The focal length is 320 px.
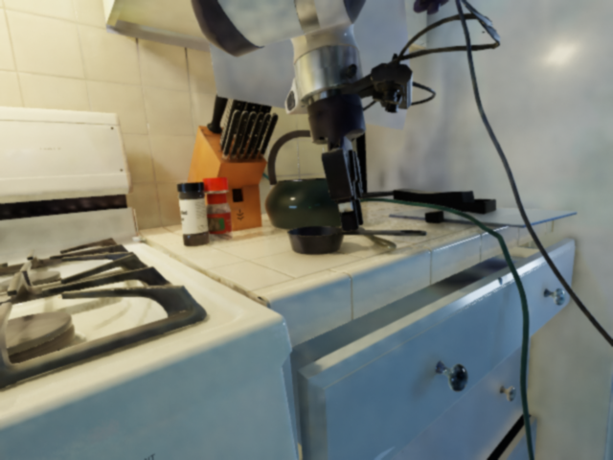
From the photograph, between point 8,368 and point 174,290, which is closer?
point 8,368

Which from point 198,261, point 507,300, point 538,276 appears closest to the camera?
point 198,261

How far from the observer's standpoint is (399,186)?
1068 millimetres

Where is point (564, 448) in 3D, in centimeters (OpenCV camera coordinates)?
(63.8, 53.8, 80.1)

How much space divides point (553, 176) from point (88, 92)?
1.048 metres

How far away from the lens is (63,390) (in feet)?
0.591

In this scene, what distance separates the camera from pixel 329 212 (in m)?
0.621

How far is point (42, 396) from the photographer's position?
0.579ft

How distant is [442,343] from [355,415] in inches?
5.99

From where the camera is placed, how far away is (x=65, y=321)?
29.6cm

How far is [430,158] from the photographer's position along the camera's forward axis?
3.177ft

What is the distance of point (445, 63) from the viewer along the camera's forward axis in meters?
0.892

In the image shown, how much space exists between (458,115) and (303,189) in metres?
0.548

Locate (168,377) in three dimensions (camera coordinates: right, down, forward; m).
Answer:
(-0.087, 0.092, 0.204)

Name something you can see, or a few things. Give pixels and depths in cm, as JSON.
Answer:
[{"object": "small black measuring cup", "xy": [302, 239], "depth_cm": 44.5}, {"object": "burner grate", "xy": [154, 287], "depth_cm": 27.2}, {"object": "kitchen knife", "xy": [244, 140], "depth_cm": 61.4}]

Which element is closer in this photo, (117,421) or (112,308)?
(117,421)

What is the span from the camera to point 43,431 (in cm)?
16.7

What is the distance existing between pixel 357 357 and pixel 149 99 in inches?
30.09
